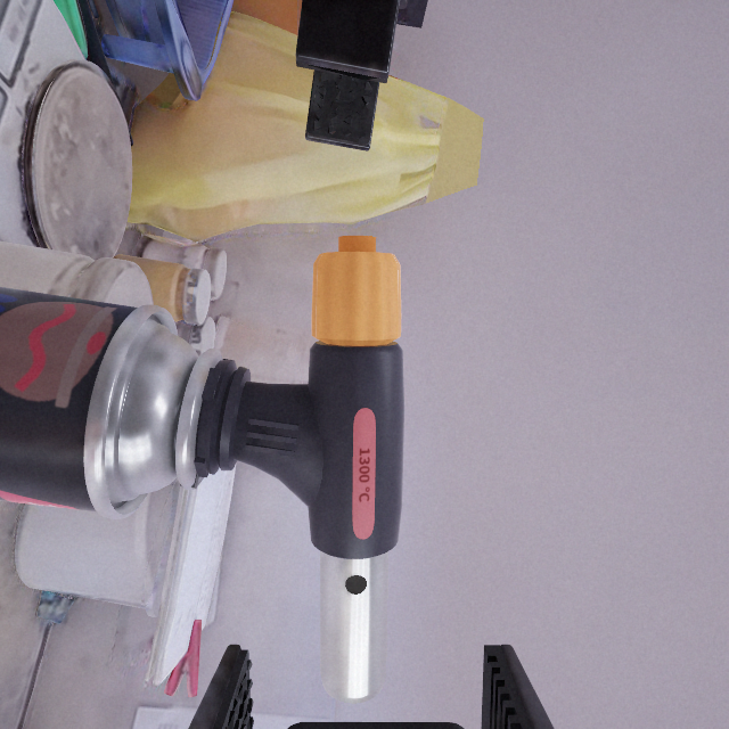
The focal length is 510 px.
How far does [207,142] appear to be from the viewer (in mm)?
451

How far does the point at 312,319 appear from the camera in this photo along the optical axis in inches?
6.16

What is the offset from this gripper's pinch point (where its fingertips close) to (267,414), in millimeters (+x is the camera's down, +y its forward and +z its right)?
(-69, 20, -30)

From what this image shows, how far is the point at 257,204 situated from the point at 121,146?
0.132m

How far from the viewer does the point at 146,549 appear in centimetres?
38.8

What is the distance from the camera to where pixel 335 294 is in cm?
14.5

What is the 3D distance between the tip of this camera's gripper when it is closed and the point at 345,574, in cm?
3.3

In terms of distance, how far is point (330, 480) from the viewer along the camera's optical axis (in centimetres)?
15.2

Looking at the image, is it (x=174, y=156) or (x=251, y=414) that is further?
(x=174, y=156)

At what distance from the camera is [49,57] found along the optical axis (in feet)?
1.019

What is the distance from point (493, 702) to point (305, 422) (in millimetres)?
85

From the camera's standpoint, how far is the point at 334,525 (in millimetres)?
154

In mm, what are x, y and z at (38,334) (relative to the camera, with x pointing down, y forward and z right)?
(-8, 131, -83)

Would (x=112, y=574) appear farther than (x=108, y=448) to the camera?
Yes

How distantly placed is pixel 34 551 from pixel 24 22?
1.167ft

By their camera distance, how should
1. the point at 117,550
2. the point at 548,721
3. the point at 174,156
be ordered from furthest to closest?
the point at 174,156 > the point at 117,550 > the point at 548,721

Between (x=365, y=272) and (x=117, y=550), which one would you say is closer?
(x=365, y=272)

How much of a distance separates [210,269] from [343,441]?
17.57 inches

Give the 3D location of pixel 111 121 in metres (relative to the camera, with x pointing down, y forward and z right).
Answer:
(-0.176, 0.371, -0.183)

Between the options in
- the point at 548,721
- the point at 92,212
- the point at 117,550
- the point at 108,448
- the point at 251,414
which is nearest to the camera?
the point at 548,721

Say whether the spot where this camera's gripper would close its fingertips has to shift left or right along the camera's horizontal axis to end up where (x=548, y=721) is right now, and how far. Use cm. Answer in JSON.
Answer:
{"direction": "right", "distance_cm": 3.7}

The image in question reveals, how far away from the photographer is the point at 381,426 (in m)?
0.150

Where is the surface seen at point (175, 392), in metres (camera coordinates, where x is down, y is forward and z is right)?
(0.008, 0.142, -0.052)

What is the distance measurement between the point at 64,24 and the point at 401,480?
356mm

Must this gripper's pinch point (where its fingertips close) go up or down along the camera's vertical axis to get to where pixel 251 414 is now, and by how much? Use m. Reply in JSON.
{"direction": "up", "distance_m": 0.069}

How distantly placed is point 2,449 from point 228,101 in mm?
411

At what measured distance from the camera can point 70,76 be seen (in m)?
0.311
